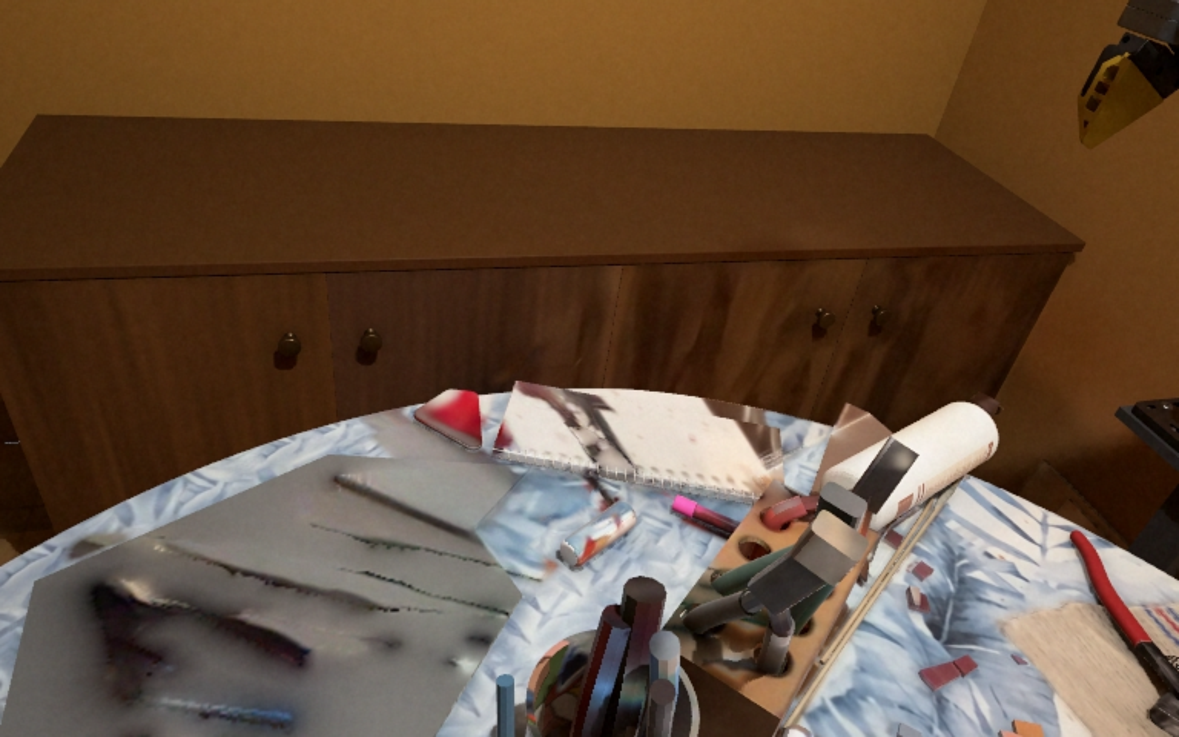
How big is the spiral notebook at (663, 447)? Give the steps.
Real span ≈ 25.3 cm
Endpoints: (503, 419), (782, 469)
Span in pixels = √((782 − 503)² + (469 − 419)²) = 283 px
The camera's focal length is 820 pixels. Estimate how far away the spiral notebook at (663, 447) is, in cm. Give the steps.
Depth = focal length × real span ÷ span in pixels = 820 × 25.3 ÷ 283 = 73.3 cm
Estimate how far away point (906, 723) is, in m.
0.554
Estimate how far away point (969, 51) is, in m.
1.727
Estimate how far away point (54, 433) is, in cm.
115.1
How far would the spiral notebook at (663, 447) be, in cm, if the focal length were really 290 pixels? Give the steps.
Depth = focal length × real span ÷ span in pixels = 290 × 25.3 ÷ 283 = 25.9 cm
